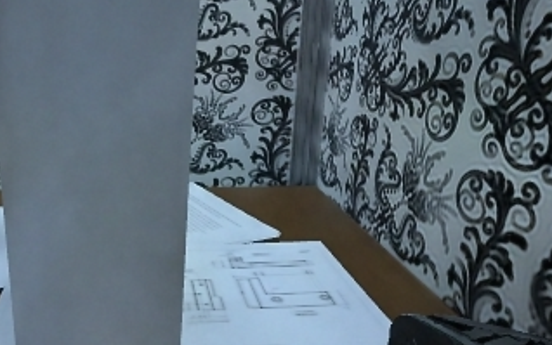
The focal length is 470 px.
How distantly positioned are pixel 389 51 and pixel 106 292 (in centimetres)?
45.8

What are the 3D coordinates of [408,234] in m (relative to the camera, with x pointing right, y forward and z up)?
(0.119, 0.479, -0.060)

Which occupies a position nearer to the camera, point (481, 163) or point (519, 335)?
point (519, 335)

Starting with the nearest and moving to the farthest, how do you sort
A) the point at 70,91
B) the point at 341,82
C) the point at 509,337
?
1. the point at 509,337
2. the point at 70,91
3. the point at 341,82

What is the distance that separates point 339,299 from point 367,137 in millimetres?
230

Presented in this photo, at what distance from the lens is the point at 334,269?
44.2cm

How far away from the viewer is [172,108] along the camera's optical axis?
0.247ft

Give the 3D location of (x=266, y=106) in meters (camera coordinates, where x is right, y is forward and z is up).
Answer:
(-0.020, 0.740, 0.098)

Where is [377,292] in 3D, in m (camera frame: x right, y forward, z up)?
(0.081, 0.420, -0.102)

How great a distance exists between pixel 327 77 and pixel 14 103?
0.624m

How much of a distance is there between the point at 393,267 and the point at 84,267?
0.399 meters

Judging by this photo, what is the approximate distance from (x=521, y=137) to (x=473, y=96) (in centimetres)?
5.8

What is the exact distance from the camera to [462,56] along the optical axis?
389 millimetres

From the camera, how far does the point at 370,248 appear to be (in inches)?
20.00

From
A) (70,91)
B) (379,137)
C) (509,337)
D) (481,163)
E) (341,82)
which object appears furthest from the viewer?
(341,82)

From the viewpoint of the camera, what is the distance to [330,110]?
70.0 centimetres

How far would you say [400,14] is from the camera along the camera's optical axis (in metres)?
0.488

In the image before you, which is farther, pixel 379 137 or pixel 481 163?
pixel 379 137

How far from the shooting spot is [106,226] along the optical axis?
9.5 cm

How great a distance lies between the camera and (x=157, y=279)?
3.36 inches

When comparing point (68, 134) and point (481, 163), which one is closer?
point (68, 134)

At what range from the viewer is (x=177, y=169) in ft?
0.251

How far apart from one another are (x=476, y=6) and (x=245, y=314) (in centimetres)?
27.1
